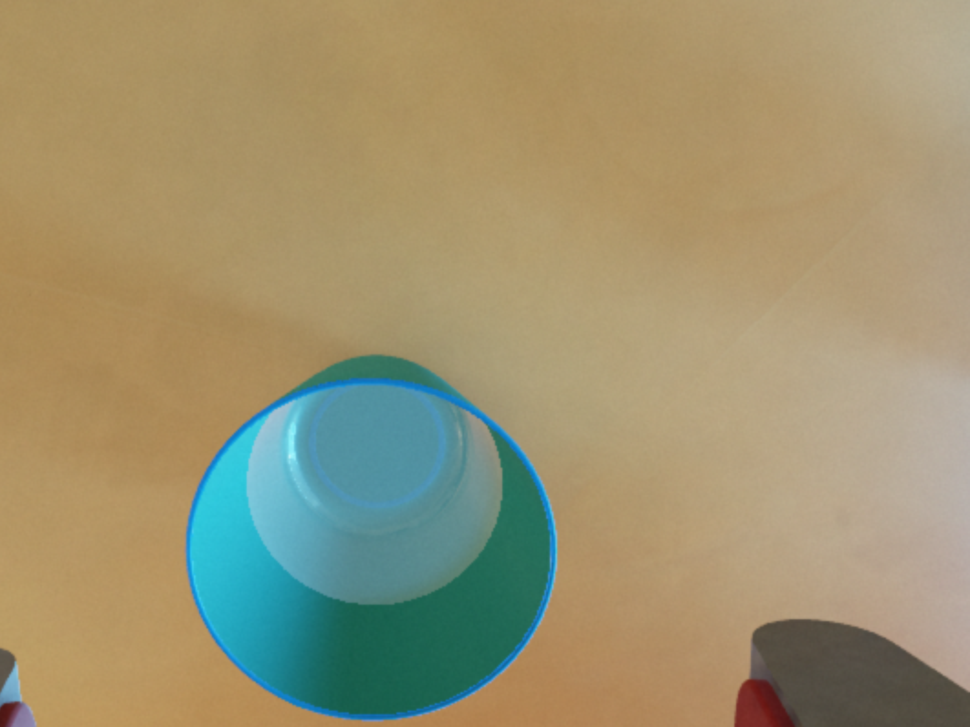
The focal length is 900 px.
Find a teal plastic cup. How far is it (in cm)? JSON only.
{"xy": [344, 503], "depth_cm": 23.3}
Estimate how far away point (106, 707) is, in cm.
29.7
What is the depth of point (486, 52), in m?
0.238
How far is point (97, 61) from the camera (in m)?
0.239
